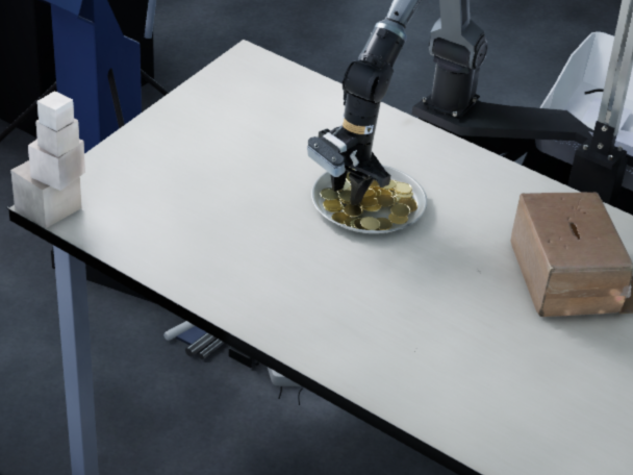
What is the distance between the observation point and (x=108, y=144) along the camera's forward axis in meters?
2.363

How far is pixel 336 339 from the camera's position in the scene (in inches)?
78.56

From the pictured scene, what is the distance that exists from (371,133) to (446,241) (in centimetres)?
22.3

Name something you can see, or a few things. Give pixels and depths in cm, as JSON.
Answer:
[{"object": "brown cardboard box", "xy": [599, 272], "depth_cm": 200.9}, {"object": "gray plate", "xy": [324, 182], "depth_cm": 229.8}, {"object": "wooden cube", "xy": [51, 210], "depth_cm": 215.2}]

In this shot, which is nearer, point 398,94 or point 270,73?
point 270,73

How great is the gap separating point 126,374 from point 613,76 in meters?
1.309

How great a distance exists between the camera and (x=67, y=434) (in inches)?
110.54

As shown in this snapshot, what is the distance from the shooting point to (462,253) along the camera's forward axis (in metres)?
2.179

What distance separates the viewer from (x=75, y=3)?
3207 mm

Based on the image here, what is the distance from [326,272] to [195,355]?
97.9 cm

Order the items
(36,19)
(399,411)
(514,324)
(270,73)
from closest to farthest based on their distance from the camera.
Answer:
(399,411) → (514,324) → (270,73) → (36,19)

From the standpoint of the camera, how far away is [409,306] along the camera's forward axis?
2.065m

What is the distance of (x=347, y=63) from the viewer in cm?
410.7

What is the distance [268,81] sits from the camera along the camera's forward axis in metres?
2.565

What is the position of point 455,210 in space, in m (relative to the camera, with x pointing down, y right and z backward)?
(-0.046, 0.242, -2.272)

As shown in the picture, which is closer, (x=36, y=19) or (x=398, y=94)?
(x=36, y=19)

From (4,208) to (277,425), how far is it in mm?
1039

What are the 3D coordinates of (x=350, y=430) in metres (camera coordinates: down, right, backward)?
(0.425, 0.074, -2.870)
